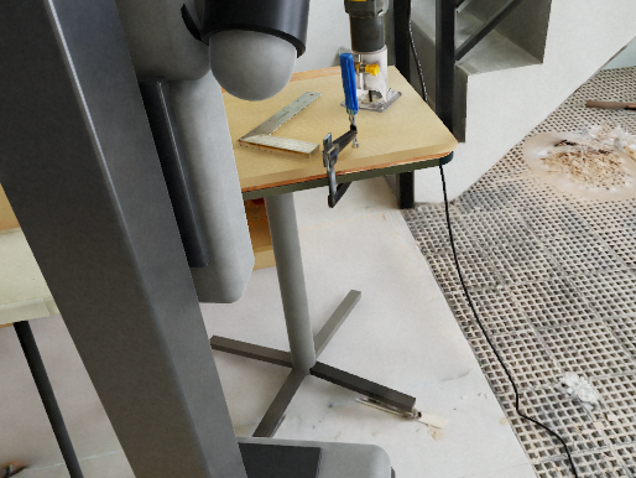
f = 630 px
Estimate the camera's range to the table at [286, 274]. I need it in millimeters. Just the number.
Answer: 1473
Camera distance of the crumpled white scrap at [585, 389], in millimeters? Just the number.
Answer: 1552
I'm wondering how far the crumpled white scrap at [585, 389] is from the table at [286, 274]. I need it in millimeters. Just the number.
Answer: 804
dist pixel [55, 112] to pixel [93, 157], in millimeters? Just the number.
Answer: 44
Does pixel [403, 135] fall at a range of less than 2700 millimeters from the camera?
Answer: yes
Taking 2000 millimeters as the threshold, is the steel try square at [308, 151] beyond it from the camera?
Answer: no
Between the blue handled bar clamp at [337, 145] and the steel try square at [308, 151], how far is it, in millimeters? Just the number.
Answer: 68
Guess how far pixel [283, 460] is from the lens. I need it in millimeters. Just the number.
Answer: 1253
